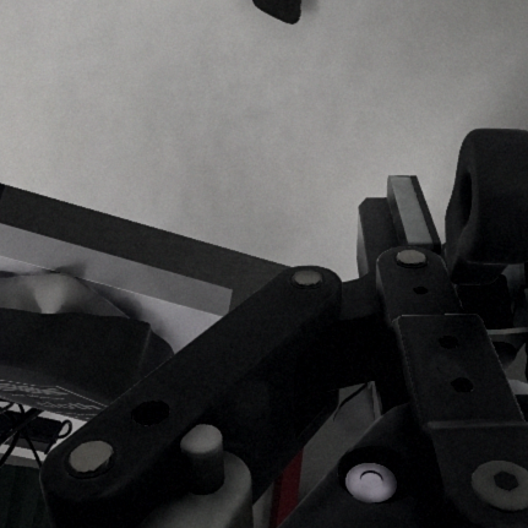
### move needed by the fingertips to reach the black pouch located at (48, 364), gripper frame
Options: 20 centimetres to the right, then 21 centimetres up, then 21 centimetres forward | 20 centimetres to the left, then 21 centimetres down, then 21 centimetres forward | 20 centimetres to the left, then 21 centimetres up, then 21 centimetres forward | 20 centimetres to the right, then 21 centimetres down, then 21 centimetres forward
20 centimetres to the left, then 21 centimetres down, then 21 centimetres forward

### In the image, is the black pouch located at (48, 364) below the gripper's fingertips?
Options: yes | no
yes

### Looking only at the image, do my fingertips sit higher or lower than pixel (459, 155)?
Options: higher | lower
lower

